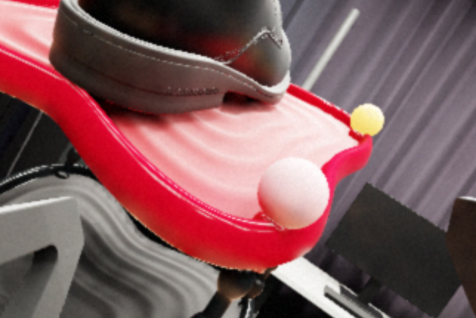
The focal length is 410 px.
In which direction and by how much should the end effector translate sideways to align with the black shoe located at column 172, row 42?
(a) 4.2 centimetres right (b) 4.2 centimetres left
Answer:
b
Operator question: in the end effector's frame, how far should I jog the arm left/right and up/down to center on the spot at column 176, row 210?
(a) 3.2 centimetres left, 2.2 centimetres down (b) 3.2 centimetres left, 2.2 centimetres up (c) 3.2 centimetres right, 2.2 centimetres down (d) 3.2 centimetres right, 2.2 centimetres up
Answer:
a
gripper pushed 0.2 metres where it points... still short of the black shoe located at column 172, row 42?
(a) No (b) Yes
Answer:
a
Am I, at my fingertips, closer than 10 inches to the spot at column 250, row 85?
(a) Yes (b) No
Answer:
a
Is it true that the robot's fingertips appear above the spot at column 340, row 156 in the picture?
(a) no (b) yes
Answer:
a
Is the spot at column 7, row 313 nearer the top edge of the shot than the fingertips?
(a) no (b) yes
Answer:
a
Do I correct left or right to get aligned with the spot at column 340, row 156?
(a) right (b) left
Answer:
a
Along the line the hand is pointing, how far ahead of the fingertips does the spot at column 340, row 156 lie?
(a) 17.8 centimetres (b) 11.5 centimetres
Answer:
a
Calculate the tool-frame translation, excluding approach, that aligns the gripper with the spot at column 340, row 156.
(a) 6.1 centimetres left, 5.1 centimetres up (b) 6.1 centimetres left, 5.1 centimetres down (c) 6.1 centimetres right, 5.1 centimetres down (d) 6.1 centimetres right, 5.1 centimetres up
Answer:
c
